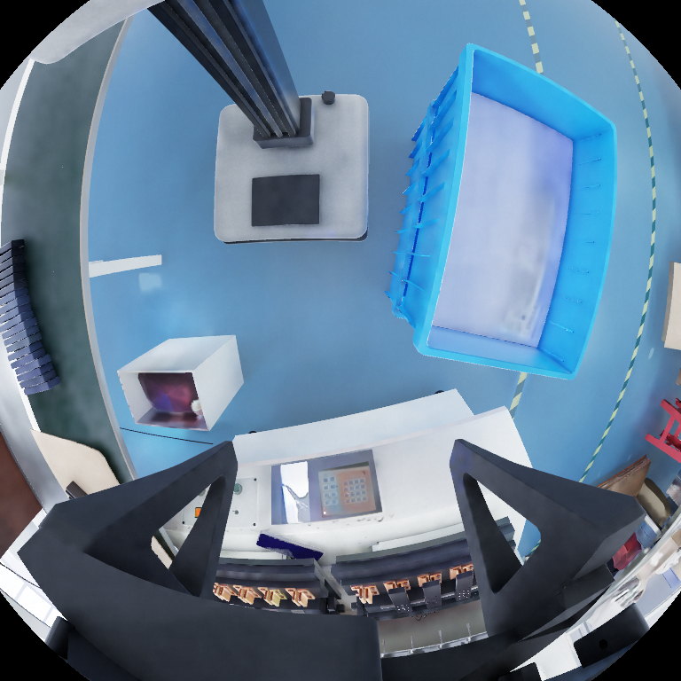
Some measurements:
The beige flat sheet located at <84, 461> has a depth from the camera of 43.7 centimeters.
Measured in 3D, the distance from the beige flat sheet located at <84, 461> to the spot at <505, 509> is 95.8 centimeters.
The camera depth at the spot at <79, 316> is 33.7 centimeters.
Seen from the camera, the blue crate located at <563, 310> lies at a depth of 56.5 centimeters.
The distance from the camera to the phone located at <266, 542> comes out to 53.3 centimeters.
